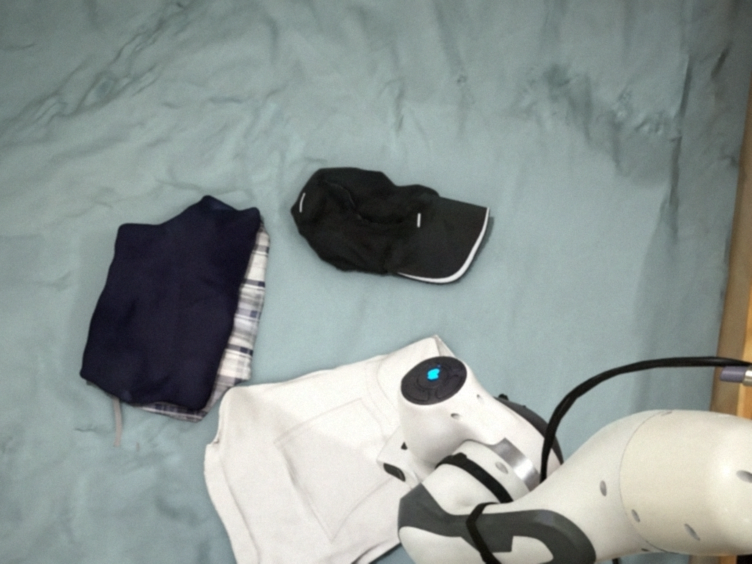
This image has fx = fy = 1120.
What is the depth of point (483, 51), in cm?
168.7
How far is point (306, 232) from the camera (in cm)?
154.5
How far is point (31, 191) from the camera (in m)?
1.602
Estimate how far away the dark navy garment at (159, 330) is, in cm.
151.7
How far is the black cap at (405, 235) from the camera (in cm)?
153.7
